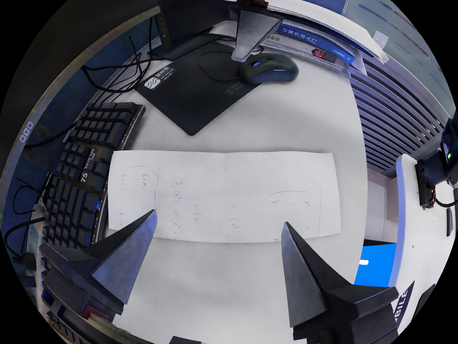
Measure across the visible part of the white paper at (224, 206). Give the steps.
True size ≈ 10.5 cm
Endpoints: (224, 153), (224, 242)
Apparent size = 242 - 153 = 89 px
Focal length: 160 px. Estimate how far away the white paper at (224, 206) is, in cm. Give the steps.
Distance = focal length × true size / apparent size = 160 × 10.5 / 89 = 18.9 cm
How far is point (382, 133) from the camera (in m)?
0.65
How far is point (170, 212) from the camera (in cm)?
17.2
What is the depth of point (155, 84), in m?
0.27
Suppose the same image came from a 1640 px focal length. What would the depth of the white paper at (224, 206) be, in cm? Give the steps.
Distance = focal length × true size / apparent size = 1640 × 10.5 / 89 = 193.5 cm
